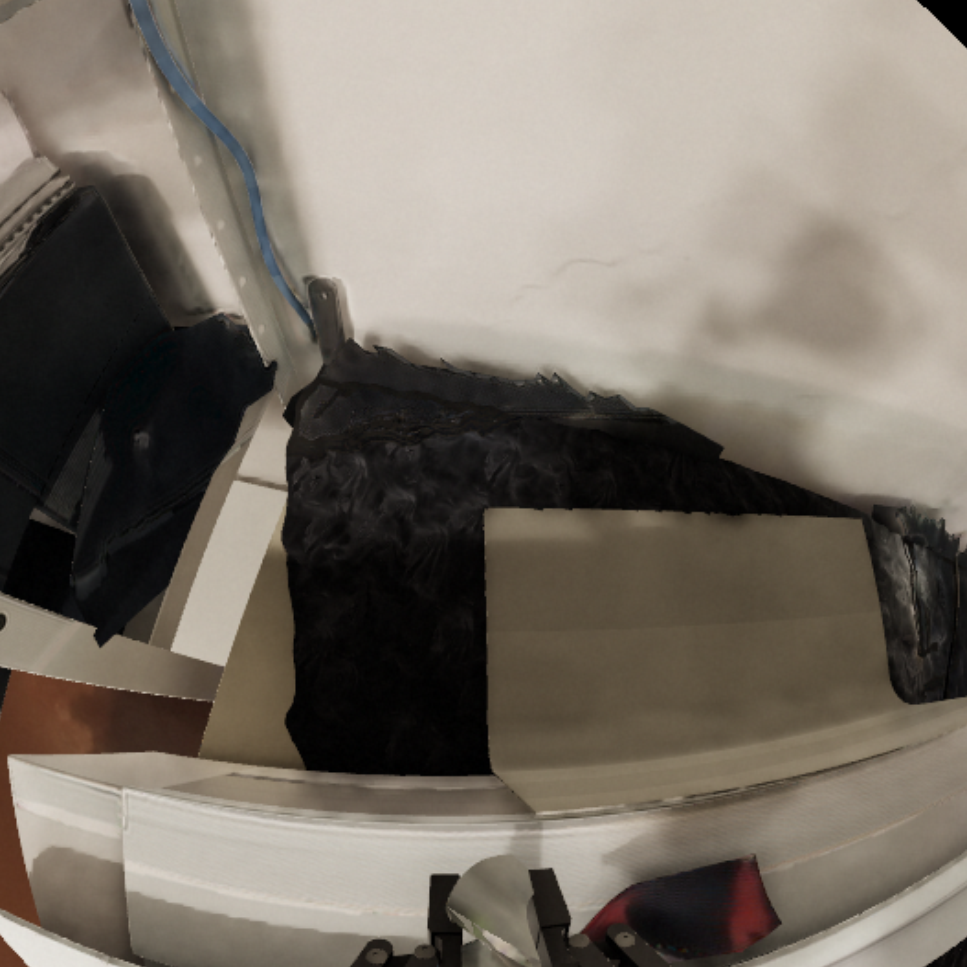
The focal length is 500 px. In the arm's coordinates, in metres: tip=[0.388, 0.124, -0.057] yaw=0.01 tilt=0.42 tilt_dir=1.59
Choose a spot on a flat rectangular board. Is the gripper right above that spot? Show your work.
Flat rectangular board: at (707, 610)
Spot straight below the gripper: (480, 865)
Gap right in the picture ≈ 0.175 m
Gap up in the picture ≈ 0.112 m
Picture right, in the arm's axes = (cos(yaw), sin(yaw)) = (cos(0.01), sin(0.01)) = (1.000, 0.010)
Picture up, in the arm's axes = (-sin(yaw), cos(yaw)) = (-0.010, 1.000)
Move = gap right · picture right + gap up · picture up = 0.175 · (1.000, 0.010) + 0.112 · (-0.010, 1.000) = (0.174, 0.114) m
New position = tip + move = (0.388, 0.124) + (0.174, 0.114) = (0.562, 0.238) m
Length of the move = √(0.174² + 0.114²) = 0.208 m
Lined up (within 0.02 m)? 0.208 ≥ 0.02, so no
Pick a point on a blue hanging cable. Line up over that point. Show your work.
Blue hanging cable: at (252, 191)
Spot straight below the gripper: (480, 865)
Gap right in the picture ≈ -0.124 m
Gap up in the picture ≈ 0.331 m
Picture right, in the arm's axes = (cos(yaw), sin(yaw)) = (cos(0.01), sin(0.01)) = (1.000, 0.010)
Picture up, in the arm's axes = (-sin(yaw), cos(yaw)) = (-0.010, 1.000)
Move = gap right · picture right + gap up · picture up = -0.124 · (1.000, 0.010) + 0.331 · (-0.010, 1.000) = (-0.127, 0.330) m
New position = tip + move = (0.388, 0.124) + (-0.127, 0.330) = (0.261, 0.454) m
Length of the move = √((-0.127)² + 0.330²) = 0.354 m
Lined up already (within 0.02 m)? 0.354 ≥ 0.02, so no
